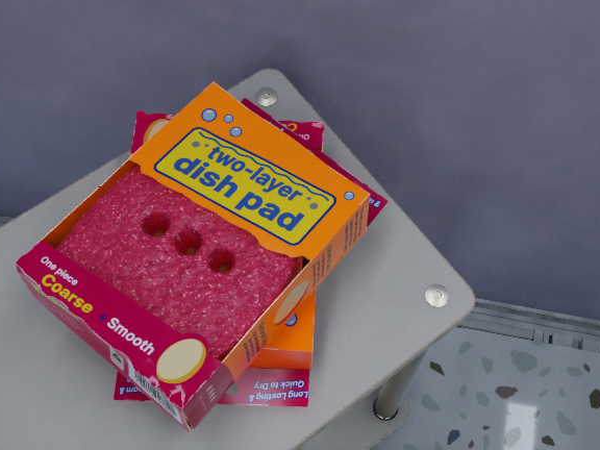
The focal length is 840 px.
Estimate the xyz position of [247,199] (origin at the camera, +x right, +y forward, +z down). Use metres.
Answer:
(-0.025, 0.397, -0.012)

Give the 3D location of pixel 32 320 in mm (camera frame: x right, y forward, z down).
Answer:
(-144, 459, 52)

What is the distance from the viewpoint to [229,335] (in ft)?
1.225

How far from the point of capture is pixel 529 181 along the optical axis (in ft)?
2.084

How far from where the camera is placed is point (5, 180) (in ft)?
2.725

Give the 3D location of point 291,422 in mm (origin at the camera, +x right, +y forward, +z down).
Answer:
(-5, 436, 103)

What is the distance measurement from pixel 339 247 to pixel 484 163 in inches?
9.97

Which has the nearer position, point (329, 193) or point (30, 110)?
point (329, 193)

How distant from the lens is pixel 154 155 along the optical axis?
408mm

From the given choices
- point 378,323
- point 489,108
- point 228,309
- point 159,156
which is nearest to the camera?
point 228,309

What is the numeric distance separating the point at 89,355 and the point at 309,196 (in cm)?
15.3

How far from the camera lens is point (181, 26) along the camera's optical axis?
0.545 m

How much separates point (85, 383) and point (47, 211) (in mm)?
105

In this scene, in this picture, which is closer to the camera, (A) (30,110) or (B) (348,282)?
(B) (348,282)

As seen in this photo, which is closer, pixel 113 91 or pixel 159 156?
pixel 159 156

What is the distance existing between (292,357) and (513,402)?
1.425 feet

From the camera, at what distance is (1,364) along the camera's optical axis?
17.67 inches

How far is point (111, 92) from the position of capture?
638mm

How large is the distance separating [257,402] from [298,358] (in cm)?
3.5

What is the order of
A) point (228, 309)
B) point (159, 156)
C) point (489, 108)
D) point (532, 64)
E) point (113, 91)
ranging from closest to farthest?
point (228, 309)
point (159, 156)
point (532, 64)
point (489, 108)
point (113, 91)

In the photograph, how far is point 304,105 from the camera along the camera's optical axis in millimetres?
516

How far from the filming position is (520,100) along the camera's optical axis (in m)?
0.544

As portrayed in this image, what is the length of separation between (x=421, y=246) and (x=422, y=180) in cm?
19.7
